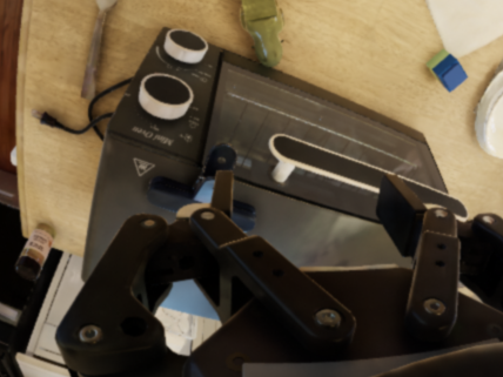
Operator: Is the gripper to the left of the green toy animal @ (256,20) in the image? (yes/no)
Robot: No
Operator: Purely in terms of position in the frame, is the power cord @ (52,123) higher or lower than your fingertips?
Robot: In the frame, the power cord @ (52,123) appears higher than the fingertips.
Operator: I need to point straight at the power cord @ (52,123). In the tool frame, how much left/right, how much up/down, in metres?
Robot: Go 0.290 m to the left and 0.051 m down.
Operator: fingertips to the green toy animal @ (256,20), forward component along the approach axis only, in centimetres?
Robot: Roughly 21.6 cm ahead of the tips.
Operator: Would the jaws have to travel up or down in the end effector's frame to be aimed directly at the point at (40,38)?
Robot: In gripper coordinates, the vertical direction toward the point at (40,38) is up.
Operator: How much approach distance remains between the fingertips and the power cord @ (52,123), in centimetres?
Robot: 29.2 cm along the approach axis.
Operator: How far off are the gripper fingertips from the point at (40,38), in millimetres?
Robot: Around 407 mm to the point at (40,38).
